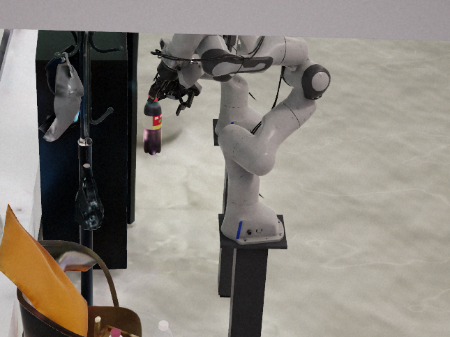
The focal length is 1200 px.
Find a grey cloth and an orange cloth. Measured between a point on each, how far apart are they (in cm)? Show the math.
Grey cloth: pixel (65, 80), depth ≈ 416.0 cm
Orange cloth: pixel (49, 293), depth ≈ 417.9 cm
Difference in the image plane ≈ 74.2 cm
Depth difference = 417.9 − 416.0 = 1.9 cm
Straight-line distance = √(difference in the image plane² + depth difference²) = √(74.2² + 1.9²) = 74.2 cm
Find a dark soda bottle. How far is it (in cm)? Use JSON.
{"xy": [151, 124], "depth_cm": 409.5}
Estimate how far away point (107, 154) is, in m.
5.062
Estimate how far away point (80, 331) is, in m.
4.296
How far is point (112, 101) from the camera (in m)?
4.924
